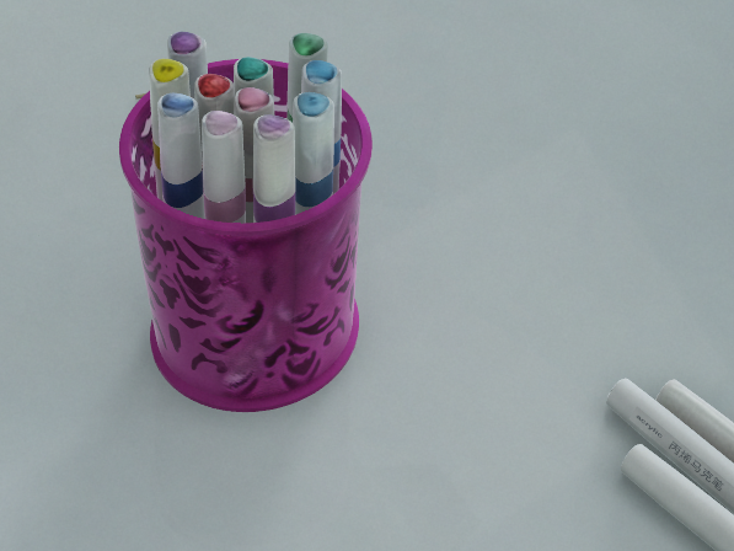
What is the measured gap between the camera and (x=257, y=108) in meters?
0.567

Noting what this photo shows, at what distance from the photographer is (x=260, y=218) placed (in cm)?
58.5

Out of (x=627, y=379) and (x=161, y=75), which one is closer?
(x=161, y=75)

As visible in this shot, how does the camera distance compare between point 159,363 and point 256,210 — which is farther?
point 159,363

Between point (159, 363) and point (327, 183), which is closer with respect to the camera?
point (327, 183)

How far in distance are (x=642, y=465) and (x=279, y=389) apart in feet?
0.430

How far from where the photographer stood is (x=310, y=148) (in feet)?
1.886

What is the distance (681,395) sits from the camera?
644 mm

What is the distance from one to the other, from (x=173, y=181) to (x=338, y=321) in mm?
93

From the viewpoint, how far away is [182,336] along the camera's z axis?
2.061 ft

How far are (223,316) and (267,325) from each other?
0.016m

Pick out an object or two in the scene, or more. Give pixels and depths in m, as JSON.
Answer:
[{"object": "magenta marker holder", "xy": [256, 313], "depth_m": 0.610}]

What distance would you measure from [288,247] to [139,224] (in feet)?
0.181

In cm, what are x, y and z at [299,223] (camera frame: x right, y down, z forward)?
(-2.2, -1.7, 57.9)

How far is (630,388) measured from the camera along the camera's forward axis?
0.645 metres

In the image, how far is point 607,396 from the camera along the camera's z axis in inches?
25.57

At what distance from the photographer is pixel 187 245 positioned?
1.932 ft

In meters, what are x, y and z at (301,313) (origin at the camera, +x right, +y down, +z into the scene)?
(-0.023, 0.013, 0.619)
